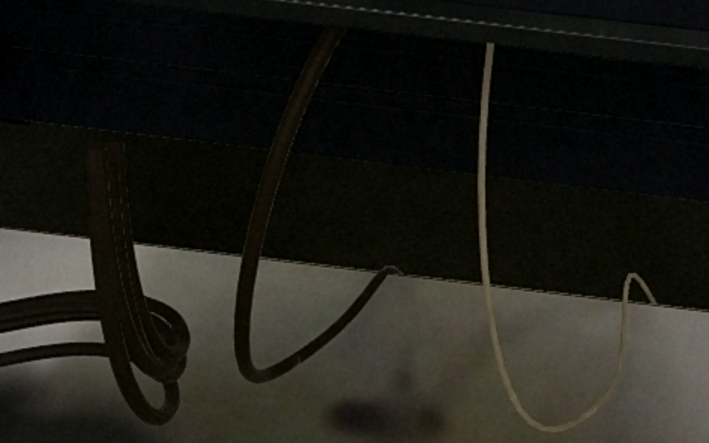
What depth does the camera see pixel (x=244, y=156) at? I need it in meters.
1.45 meters
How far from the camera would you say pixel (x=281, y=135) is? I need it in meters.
0.21 meters
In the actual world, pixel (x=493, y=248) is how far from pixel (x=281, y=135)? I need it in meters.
1.15 meters
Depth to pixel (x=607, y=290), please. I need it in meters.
1.28 meters
